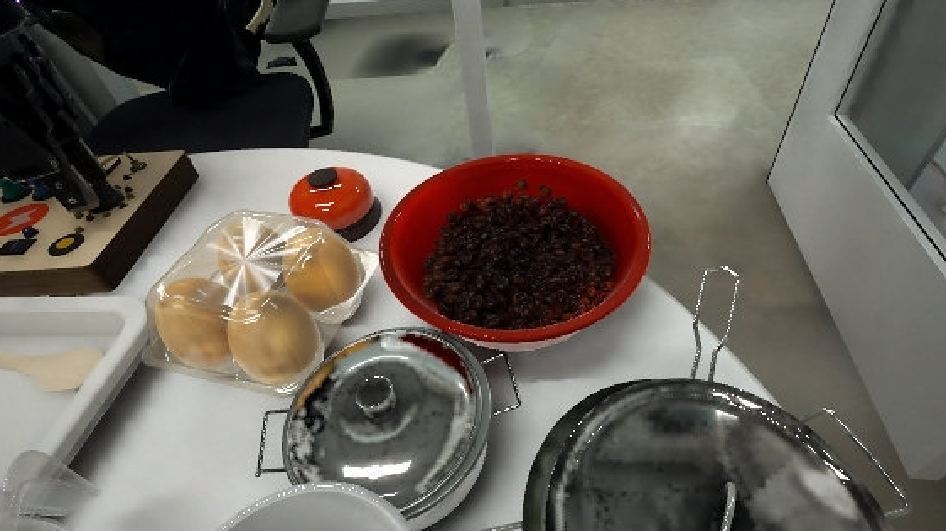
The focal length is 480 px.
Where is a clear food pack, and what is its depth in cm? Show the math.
Position in the image: (285, 287)
Opposite edges: (235, 387), (279, 214)
Size in the image = √((279 - 235)² + (387 - 214)²) = 179 px
Physical size ≈ 10.2 cm
Depth = focal length × physical size / size in the image = 480 × 10.2 / 179 = 27.4 cm
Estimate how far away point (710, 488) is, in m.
0.146
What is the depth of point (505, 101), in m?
2.038
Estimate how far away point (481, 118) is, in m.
1.428
